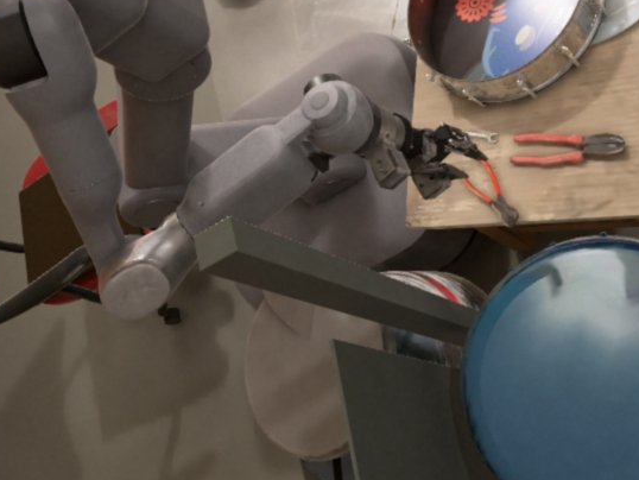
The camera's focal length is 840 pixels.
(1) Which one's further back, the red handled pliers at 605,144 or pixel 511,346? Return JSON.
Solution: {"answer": "red handled pliers at 605,144"}
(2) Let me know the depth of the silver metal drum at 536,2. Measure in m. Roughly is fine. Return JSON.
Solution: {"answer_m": 1.4}
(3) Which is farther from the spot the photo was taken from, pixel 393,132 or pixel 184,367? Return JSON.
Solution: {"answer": "pixel 184,367"}
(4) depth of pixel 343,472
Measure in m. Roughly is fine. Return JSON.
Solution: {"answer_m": 1.4}
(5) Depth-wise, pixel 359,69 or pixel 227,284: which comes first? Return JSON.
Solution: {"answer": "pixel 359,69"}
